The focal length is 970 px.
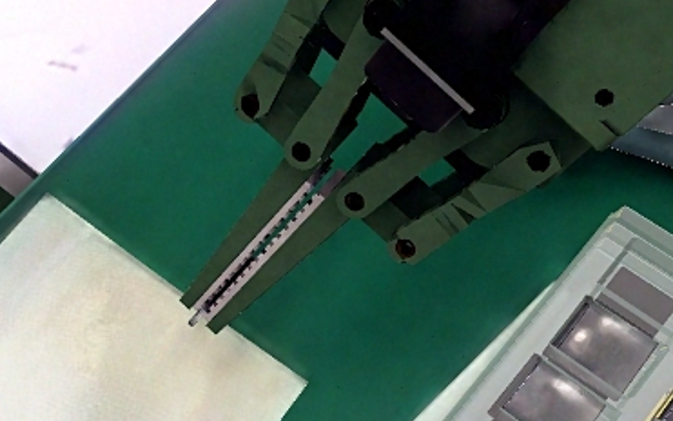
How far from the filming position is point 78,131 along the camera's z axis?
0.82 m

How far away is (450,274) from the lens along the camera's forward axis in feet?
1.28

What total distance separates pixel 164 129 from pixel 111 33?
0.49 m

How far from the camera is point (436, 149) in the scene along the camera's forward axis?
270 millimetres

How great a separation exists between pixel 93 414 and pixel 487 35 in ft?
0.69

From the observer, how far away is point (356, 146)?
0.42m

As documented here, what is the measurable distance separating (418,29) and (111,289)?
0.20 m

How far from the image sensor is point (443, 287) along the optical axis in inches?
15.20

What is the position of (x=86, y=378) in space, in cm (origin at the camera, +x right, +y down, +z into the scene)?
(-9.6, 6.4, 36.2)

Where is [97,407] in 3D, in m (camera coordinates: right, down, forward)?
(-0.090, 0.074, 0.356)

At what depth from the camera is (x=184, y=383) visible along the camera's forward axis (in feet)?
1.19

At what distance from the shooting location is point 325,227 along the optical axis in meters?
0.30

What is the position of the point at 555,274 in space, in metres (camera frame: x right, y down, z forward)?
(0.084, 0.026, 0.390)

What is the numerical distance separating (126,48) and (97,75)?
0.04 metres

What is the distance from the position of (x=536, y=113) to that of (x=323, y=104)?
0.06m

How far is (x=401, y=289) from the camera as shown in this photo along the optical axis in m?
0.39

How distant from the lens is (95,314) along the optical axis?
0.37m

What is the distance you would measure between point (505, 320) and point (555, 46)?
15.8cm
